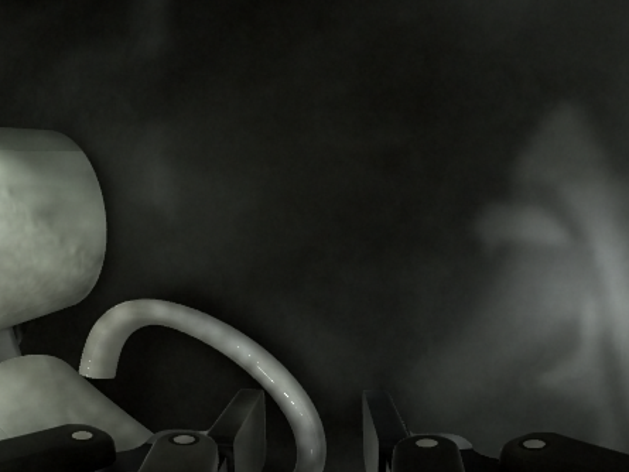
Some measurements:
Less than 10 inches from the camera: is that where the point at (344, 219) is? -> yes
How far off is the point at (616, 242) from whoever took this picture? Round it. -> 4 inches
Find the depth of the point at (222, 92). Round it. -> 5 inches
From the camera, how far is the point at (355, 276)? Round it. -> 5 inches
